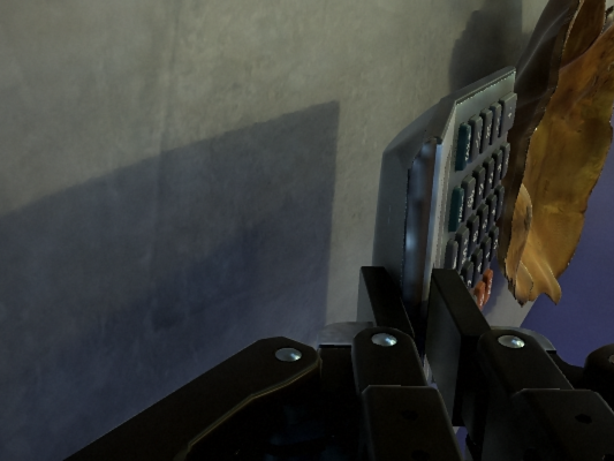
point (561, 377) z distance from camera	11 centimetres.
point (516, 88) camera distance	40 centimetres.
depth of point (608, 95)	58 centimetres.
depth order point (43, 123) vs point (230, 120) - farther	Point (230, 120).
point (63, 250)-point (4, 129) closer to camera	Point (4, 129).
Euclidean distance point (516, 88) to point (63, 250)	31 centimetres.
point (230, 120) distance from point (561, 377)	13 centimetres.
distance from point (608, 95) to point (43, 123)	54 centimetres.
